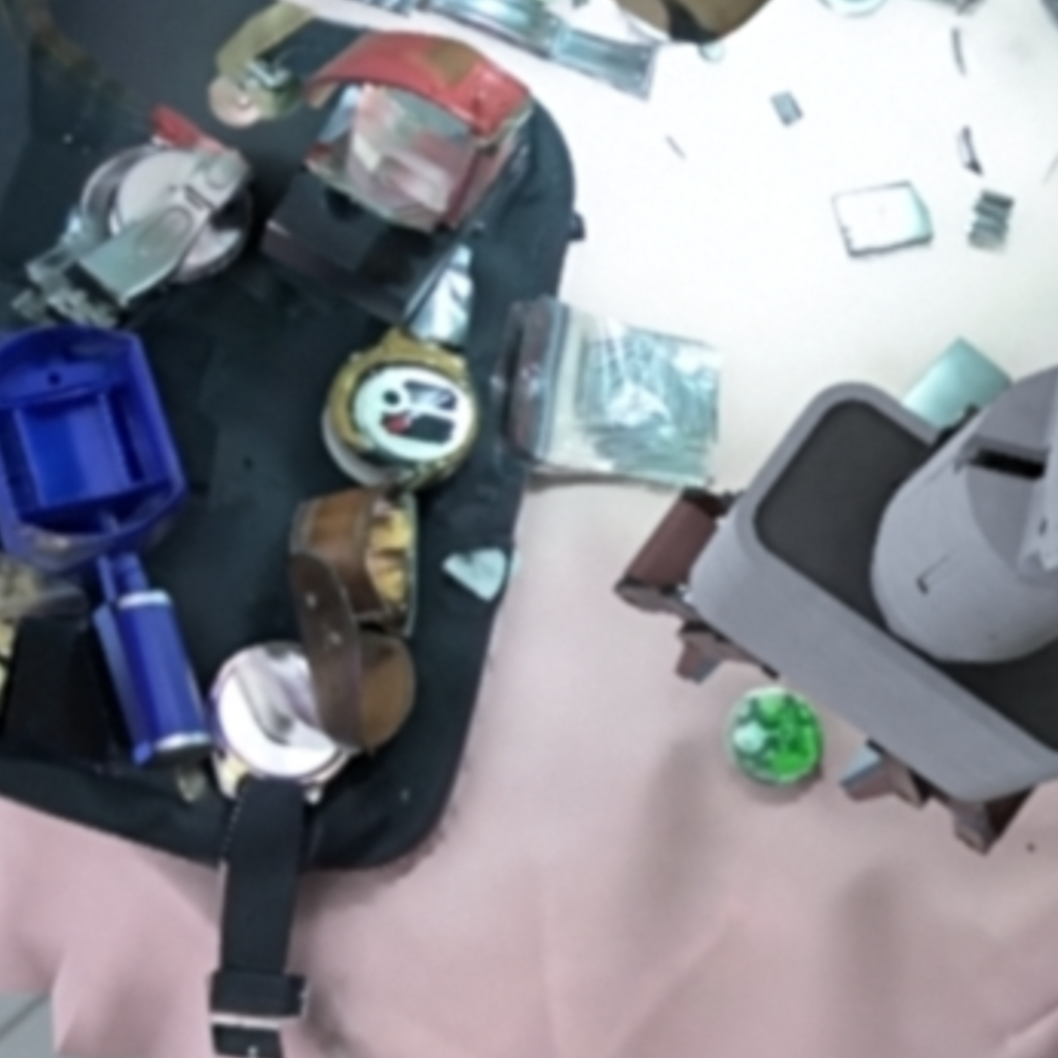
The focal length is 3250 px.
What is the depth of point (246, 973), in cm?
80.7
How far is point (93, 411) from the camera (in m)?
0.842
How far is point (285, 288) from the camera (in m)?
0.877
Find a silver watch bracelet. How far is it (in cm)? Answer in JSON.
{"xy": [496, 4], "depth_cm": 90.7}
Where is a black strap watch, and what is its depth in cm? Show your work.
Pixel: (261, 692)
Endpoints: (276, 642), (276, 1021)
Apparent size = 1021 − 642 = 379 px
Real size ≈ 9.7 cm
Distance = focal length × real size / apparent size = 3250 × 9.7 / 379 = 83.2 cm
